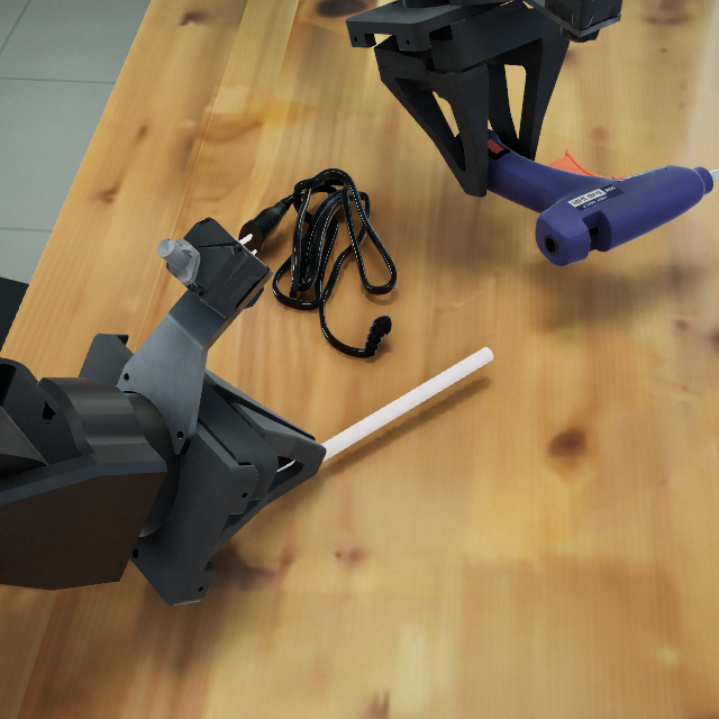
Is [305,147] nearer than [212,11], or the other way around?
[305,147]

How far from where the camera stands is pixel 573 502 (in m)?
0.598

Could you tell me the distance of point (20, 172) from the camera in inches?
79.66

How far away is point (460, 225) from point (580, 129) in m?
0.123

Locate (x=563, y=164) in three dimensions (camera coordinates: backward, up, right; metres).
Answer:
(-0.684, 0.101, 0.105)

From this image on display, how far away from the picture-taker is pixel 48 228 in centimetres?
192.1

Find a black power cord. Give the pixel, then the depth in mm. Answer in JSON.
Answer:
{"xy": [309, 260], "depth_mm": 717}

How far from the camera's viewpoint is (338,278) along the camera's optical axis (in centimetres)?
71.4

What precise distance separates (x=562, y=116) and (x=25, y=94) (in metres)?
1.542

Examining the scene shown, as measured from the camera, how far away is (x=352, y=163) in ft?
2.596

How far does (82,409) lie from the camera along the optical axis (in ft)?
1.561

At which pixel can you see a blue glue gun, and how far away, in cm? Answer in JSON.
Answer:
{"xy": [633, 208], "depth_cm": 64.2}

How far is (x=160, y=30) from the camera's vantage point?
0.907 meters

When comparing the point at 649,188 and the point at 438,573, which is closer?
the point at 438,573

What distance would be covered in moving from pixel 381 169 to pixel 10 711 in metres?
0.395

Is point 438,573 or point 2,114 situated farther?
point 2,114

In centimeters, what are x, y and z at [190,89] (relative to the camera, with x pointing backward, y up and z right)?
(-85.3, 17.4, -10.9)

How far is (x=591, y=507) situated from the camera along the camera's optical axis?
596mm

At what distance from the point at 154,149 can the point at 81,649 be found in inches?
14.11

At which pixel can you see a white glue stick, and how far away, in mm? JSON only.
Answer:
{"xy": [462, 372], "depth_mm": 634}
